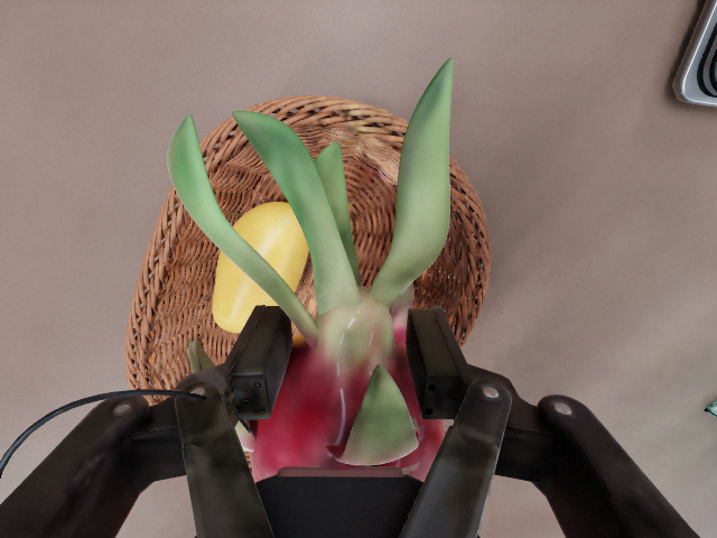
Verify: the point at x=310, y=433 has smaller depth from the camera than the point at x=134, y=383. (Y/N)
Y.
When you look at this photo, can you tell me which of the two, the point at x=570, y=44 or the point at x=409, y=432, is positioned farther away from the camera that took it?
point at x=570, y=44
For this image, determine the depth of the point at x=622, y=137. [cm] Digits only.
27.4
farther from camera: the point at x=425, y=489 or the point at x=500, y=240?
point at x=500, y=240
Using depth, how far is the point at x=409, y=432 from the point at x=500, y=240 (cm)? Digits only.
24.4
